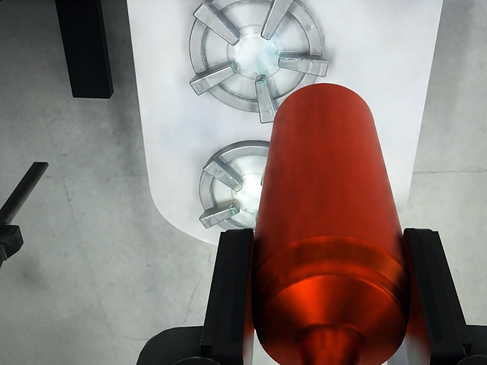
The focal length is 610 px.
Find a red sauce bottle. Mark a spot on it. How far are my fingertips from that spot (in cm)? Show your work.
Where the fingertips would meet: at (328, 255), depth ≈ 13.9 cm
Red sauce bottle: at (324, 228), depth ≈ 12.0 cm
Forward = object depth − fingertip depth = 12.0 − 13.9 = -1.9 cm
Right of the fingertips ≈ -0.1 cm
Down from the fingertips ≈ -0.8 cm
Straight-line distance = √(forward² + right² + down²) = √((-1.9)² + (-0.1)² + (-0.8)²) = 2.1 cm
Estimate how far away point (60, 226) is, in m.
1.310
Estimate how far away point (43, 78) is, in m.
1.113
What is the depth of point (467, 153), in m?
1.193
